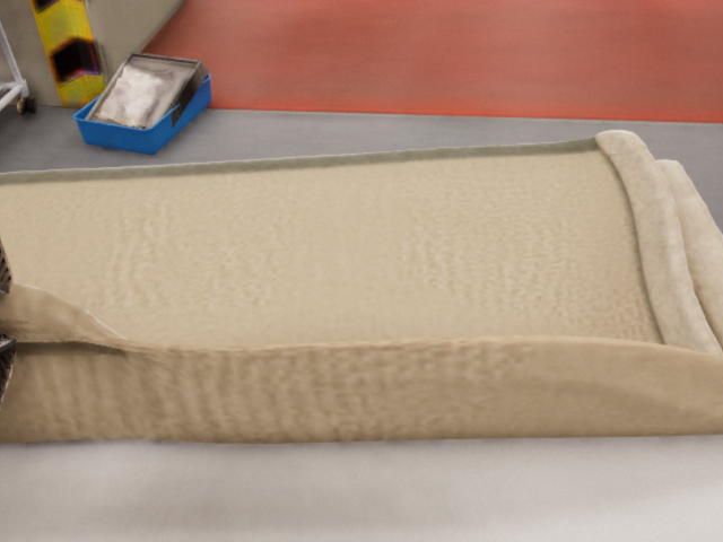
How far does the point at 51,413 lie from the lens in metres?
0.219

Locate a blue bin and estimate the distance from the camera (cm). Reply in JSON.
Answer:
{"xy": [114, 132], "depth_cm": 193.3}

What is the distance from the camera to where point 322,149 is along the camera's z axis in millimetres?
1919

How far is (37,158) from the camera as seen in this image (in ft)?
6.439

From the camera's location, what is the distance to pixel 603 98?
6.653 ft

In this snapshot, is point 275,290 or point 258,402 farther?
point 275,290

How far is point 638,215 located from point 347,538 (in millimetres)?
150

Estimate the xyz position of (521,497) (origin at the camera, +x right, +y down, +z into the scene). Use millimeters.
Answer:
(38, 54, 208)

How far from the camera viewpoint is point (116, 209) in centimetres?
30.7

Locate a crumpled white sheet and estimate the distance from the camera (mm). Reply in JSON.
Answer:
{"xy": [131, 93], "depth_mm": 1969}

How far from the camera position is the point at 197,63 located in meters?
2.000

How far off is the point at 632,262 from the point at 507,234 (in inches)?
1.58

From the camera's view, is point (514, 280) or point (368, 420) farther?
point (514, 280)

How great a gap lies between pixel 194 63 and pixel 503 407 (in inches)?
75.64

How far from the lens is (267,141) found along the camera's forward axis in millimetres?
1962

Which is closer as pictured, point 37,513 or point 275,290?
point 37,513

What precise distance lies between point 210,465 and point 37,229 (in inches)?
4.98

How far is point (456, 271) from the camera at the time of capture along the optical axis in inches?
10.61

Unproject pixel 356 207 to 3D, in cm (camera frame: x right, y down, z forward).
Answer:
(-0.2, -2.2, 30.0)
